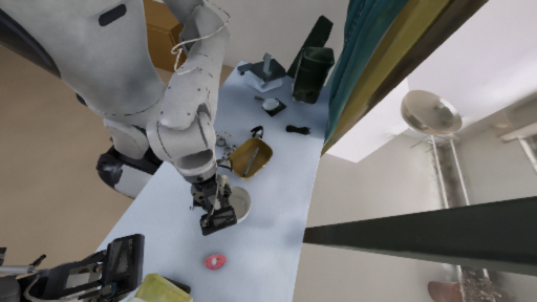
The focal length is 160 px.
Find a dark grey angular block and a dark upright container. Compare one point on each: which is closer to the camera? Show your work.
Dark grey angular block: pixel (273, 72), depth ~ 81.4 cm
Dark upright container: pixel (306, 77), depth ~ 71.6 cm
Compare the depths: 71.6 < 81.4
Closer: dark upright container
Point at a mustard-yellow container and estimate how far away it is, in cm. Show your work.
Pixel: (241, 153)
Edge pixels: (239, 146), (261, 168)
Apparent size = sqrt((261 - 239)**2 + (168 - 146)**2) = 31 px
Physical size ~ 12.4 cm
Depth = focal length * physical size / apparent size = 160 * 12.4 / 31 = 64.0 cm
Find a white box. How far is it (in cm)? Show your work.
Pixel: (249, 77)
Edge pixels: (244, 78), (276, 87)
Apparent size = sqrt((276 - 244)**2 + (87 - 78)**2) = 33 px
Physical size ~ 18.4 cm
Depth = focal length * physical size / apparent size = 160 * 18.4 / 33 = 89.2 cm
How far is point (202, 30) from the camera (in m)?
0.373
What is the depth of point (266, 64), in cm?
75.4
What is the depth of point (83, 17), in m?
0.264
